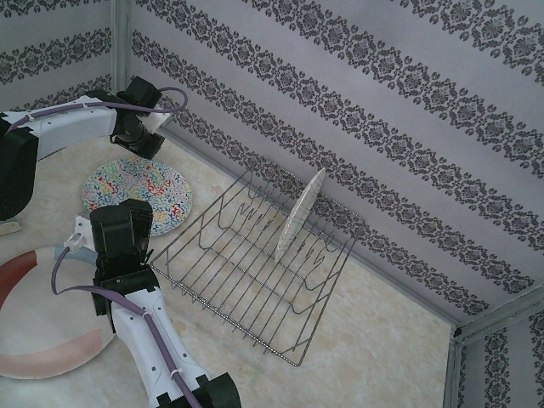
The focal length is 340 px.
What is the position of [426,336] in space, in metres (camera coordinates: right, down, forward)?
(0.396, 0.339, 0.879)

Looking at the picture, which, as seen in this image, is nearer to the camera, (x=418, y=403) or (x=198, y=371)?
(x=198, y=371)

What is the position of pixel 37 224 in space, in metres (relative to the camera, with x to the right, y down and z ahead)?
(-0.496, 0.044, 0.726)

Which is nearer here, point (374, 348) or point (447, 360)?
point (374, 348)

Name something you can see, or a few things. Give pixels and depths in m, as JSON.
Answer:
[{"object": "metal wire dish rack", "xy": [223, 317], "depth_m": 0.611}, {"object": "white plate", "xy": [311, 197], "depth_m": 0.907}]

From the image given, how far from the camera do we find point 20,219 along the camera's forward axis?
0.721 m

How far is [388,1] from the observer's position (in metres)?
0.615

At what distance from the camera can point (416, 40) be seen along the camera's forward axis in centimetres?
63.0

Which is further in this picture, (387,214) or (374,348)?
(387,214)

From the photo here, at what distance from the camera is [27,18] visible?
68.6 cm

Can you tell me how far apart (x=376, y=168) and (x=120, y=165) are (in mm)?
646

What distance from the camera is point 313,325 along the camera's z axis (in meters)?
0.791

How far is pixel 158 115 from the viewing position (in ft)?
2.668

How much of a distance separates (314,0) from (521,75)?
0.395 m

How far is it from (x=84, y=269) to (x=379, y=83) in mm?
711

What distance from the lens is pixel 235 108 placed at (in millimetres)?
900

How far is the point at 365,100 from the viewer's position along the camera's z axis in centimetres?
73.6

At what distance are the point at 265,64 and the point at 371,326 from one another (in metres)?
0.678
